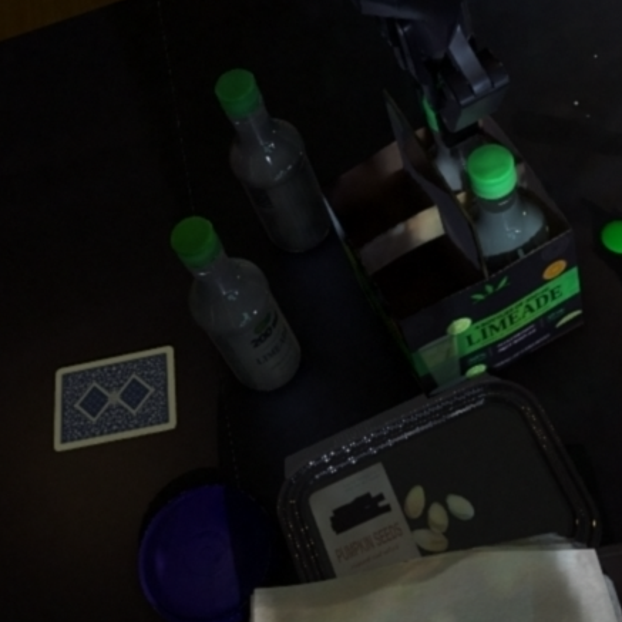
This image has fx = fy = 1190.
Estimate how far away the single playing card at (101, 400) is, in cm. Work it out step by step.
Physical size ≈ 8.8 cm
Endpoints: (55, 410), (174, 386)
Apparent size = √((174 − 55)² + (410 − 386)²) = 121 px
Depth = focal length × physical size ÷ apparent size = 1190 × 8.8 ÷ 121 = 86.5 cm
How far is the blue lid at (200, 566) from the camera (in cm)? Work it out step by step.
Physical size ≈ 8.9 cm
Endpoints: (161, 616), (253, 499)
Apparent size = √((253 − 161)² + (616 − 499)²) = 149 px
Depth = focal length × physical size ÷ apparent size = 1190 × 8.9 ÷ 149 = 71.1 cm
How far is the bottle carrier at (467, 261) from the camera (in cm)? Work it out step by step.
Physical size ≈ 16.9 cm
Endpoints: (391, 124), (521, 357)
Apparent size = √((521 − 391)² + (357 − 124)²) = 267 px
Depth = focal length × physical size ÷ apparent size = 1190 × 16.9 ÷ 267 = 75.3 cm
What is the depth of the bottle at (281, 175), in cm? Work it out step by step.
Physical size ≈ 4.7 cm
Endpoints: (244, 192), (310, 163)
Apparent size = √((310 − 244)² + (192 − 163)²) = 72 px
Depth = focal length × physical size ÷ apparent size = 1190 × 4.7 ÷ 72 = 77.7 cm
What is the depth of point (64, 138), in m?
0.967
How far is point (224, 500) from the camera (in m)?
0.750
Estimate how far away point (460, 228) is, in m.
0.658
